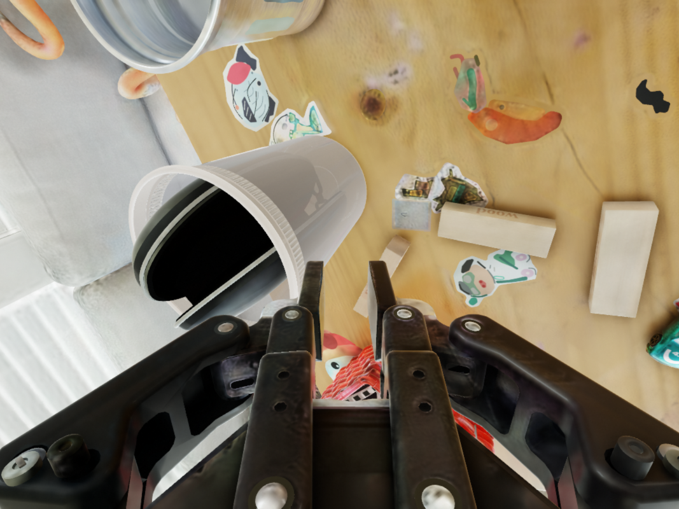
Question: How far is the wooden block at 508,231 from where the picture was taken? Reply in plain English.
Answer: The estimated depth of the wooden block at 508,231 from the camera is 25.5 cm.

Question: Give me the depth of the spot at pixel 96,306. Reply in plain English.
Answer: The camera's distance to the spot at pixel 96,306 comes out to 103.3 cm.

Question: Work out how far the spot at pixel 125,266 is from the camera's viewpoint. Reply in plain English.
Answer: The range from the camera to the spot at pixel 125,266 is 109.4 cm.

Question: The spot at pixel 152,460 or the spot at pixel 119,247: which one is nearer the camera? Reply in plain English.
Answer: Of the spot at pixel 152,460 and the spot at pixel 119,247, nearest the camera position is the spot at pixel 152,460.

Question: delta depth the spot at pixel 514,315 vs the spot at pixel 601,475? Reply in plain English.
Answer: Along the viewing axis, the spot at pixel 514,315 lies beyond the spot at pixel 601,475 by 23.5 cm.

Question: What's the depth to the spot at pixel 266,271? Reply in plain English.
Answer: The spot at pixel 266,271 has a depth from the camera of 20.8 cm.

